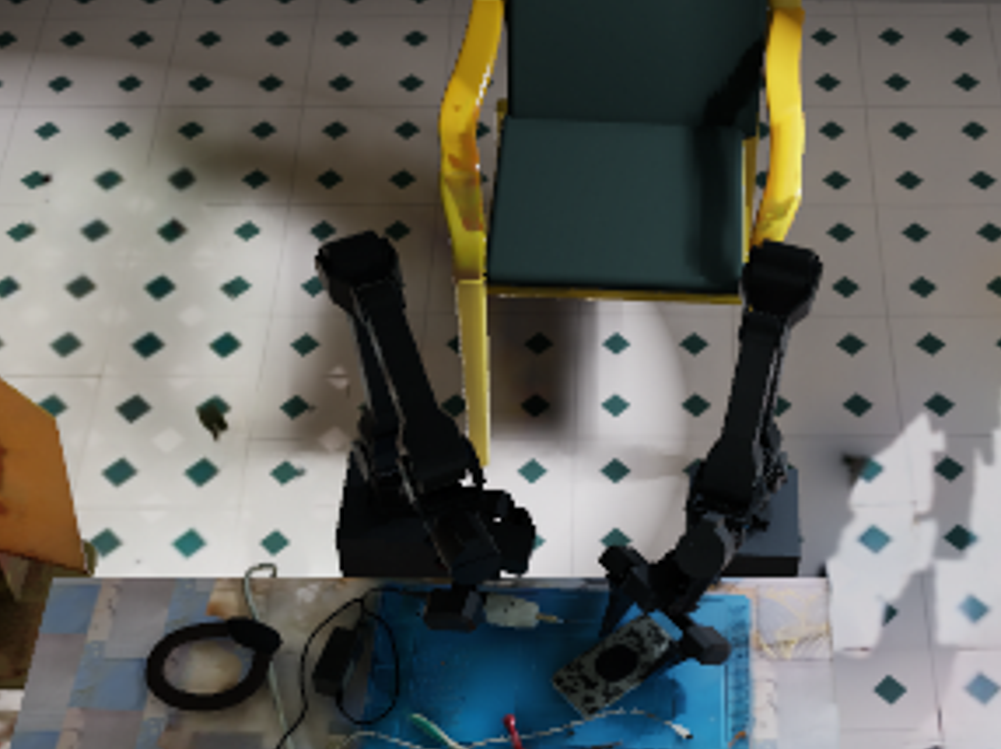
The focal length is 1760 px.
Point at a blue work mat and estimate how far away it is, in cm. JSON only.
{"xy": [488, 673], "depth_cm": 206.2}
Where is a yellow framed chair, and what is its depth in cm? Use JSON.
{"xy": [624, 162], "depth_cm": 300.4}
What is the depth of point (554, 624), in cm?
211.0
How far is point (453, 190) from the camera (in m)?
2.748
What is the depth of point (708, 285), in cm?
283.4
